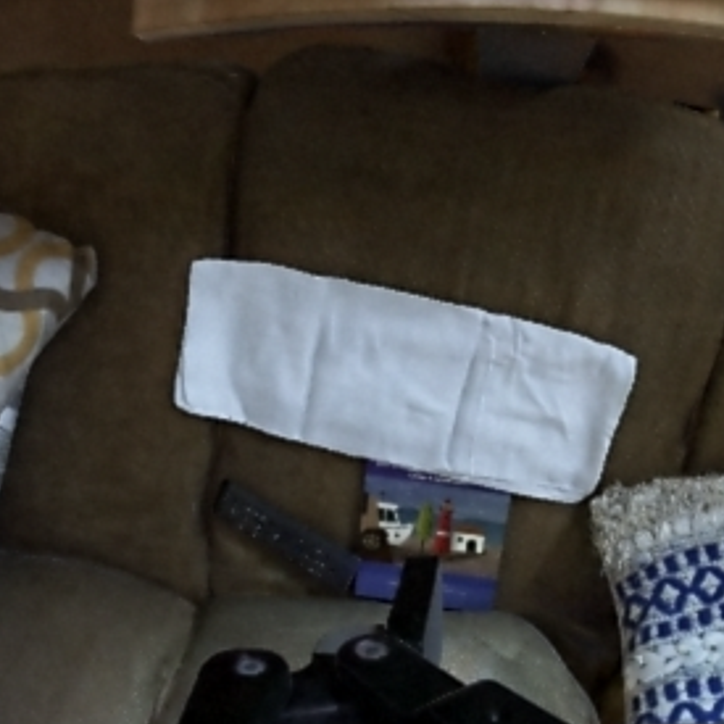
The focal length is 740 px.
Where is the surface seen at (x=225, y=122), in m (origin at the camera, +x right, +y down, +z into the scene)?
(-0.152, -0.255, 0.762)

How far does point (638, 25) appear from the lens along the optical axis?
464 mm

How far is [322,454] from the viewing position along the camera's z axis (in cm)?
79.7

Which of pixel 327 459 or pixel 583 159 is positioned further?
pixel 327 459

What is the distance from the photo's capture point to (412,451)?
2.495 ft

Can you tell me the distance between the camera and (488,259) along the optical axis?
2.348ft

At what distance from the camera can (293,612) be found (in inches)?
31.06

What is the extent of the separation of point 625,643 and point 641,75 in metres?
0.912

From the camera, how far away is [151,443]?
2.714 ft

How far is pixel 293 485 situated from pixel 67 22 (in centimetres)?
104.7

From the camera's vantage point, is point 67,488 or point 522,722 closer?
point 522,722

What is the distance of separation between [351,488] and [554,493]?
0.718ft

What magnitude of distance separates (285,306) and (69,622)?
42.0cm

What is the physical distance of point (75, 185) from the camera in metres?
0.786

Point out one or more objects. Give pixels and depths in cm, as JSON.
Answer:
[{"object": "white towel", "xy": [393, 343], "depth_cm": 75.1}, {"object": "booklet", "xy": [440, 519], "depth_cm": 77.8}, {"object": "black remote control", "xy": [251, 519], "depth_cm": 80.9}]

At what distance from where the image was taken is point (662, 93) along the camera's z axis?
1107mm

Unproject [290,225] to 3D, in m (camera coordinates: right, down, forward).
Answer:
(-0.075, -0.141, 0.759)
